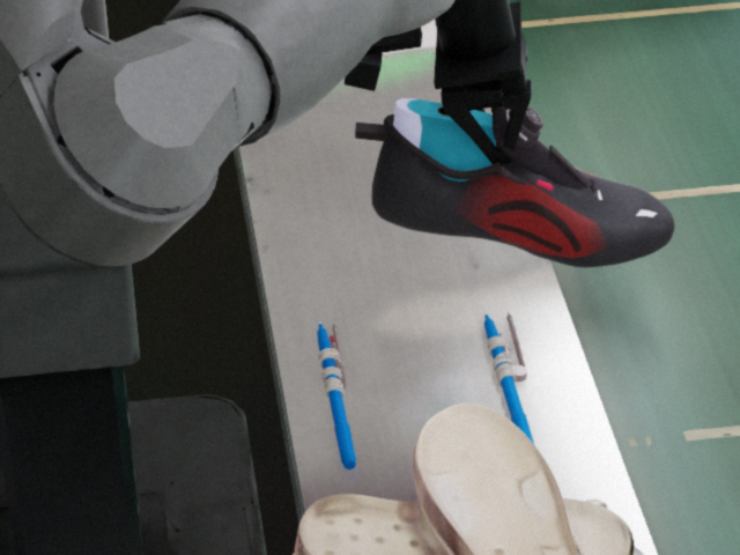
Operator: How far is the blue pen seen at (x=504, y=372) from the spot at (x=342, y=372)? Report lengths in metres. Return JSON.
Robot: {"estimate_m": 0.12}
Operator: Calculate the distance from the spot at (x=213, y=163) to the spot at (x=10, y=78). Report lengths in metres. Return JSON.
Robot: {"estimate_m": 0.13}
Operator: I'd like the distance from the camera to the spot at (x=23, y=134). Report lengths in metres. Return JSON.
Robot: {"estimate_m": 1.23}
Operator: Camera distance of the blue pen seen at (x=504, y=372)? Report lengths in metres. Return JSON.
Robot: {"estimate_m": 1.65}
